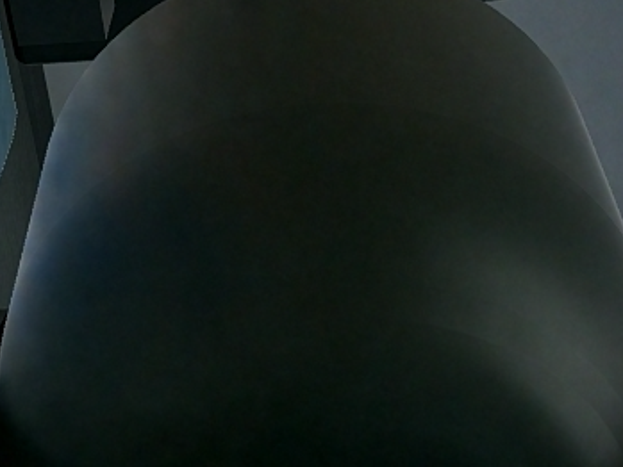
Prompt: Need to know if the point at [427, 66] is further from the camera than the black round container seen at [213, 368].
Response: Yes

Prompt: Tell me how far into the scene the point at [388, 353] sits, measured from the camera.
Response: In this image, the depth of the point at [388, 353] is roughly 10.1 cm.

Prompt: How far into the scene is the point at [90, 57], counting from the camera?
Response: In camera coordinates, the point at [90, 57] has a depth of 180.2 cm.

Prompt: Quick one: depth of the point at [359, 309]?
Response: Along the camera's viewing axis, the point at [359, 309] is 10.2 cm out.

